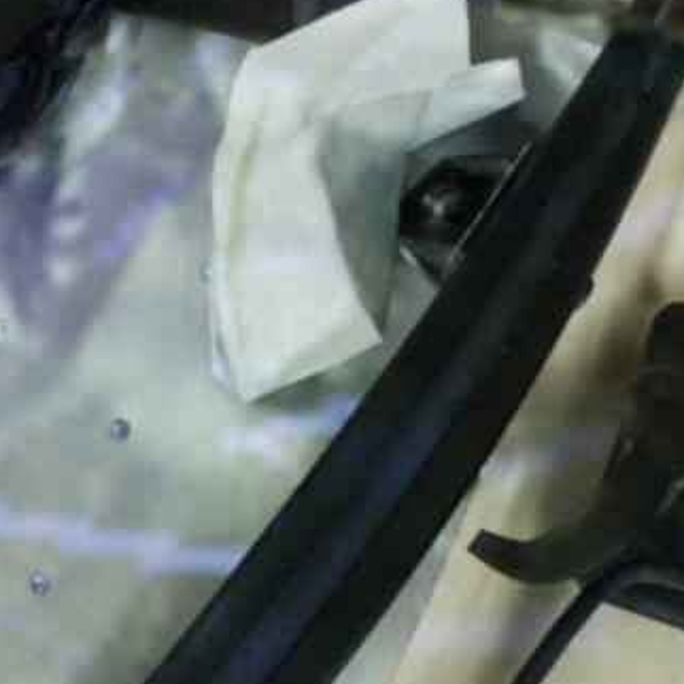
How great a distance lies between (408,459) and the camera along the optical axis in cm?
11.2

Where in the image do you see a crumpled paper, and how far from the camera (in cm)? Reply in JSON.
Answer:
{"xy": [328, 134], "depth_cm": 11.6}

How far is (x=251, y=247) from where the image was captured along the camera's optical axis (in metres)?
0.107

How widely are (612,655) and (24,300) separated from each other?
0.162m

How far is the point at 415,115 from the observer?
0.458 ft

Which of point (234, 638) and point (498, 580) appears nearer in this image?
point (234, 638)

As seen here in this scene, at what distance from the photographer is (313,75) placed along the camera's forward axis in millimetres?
116

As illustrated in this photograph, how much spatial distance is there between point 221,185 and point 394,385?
0.172ft

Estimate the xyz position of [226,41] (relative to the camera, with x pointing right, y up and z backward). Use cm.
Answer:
(-3.4, 8.6, -16.3)

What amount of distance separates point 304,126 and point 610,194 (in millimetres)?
68

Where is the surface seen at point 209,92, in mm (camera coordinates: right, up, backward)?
(-37, 67, -157)

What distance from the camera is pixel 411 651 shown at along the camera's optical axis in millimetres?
127

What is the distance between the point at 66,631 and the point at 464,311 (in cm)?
10.5

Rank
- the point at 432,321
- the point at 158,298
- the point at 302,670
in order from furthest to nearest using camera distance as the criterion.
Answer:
1. the point at 158,298
2. the point at 432,321
3. the point at 302,670

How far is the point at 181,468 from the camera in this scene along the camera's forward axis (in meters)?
0.127

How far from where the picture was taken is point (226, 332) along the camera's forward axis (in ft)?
0.392

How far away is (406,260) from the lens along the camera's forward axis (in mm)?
145

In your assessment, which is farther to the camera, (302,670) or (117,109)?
(117,109)
